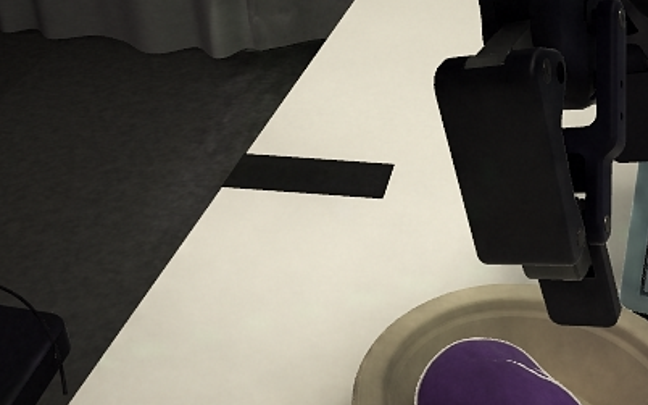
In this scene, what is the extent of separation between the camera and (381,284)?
53.8 centimetres

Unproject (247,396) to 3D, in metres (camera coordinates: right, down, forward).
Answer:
(-0.039, 0.098, 0.471)

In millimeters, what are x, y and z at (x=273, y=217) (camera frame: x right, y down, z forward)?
(-33, 9, 605)

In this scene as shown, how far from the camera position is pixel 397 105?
72.1 centimetres

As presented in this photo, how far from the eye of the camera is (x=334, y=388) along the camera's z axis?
0.471m

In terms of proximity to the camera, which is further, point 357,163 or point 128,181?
point 128,181

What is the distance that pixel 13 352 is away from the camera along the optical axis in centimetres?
57.5

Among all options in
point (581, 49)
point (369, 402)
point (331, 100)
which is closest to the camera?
point (581, 49)

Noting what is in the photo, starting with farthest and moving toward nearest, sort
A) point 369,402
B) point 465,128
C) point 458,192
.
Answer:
1. point 458,192
2. point 369,402
3. point 465,128

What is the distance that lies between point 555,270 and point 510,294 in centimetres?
20.3

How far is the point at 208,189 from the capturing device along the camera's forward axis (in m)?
2.155

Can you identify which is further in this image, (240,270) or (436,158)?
(436,158)

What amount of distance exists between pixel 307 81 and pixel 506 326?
35.9 cm

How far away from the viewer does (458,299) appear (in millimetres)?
464

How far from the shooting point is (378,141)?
2.222ft

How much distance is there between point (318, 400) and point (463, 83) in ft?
0.881

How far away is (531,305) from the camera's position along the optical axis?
0.463 metres

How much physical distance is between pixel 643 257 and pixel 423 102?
0.304 metres

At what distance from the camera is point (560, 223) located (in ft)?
0.783

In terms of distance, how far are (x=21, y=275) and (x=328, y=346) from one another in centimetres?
156.4

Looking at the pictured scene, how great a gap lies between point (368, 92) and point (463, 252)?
22.3 centimetres

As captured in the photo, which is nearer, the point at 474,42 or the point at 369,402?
the point at 369,402

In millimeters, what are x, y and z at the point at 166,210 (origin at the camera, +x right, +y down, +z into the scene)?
(-353, 18, 2093)
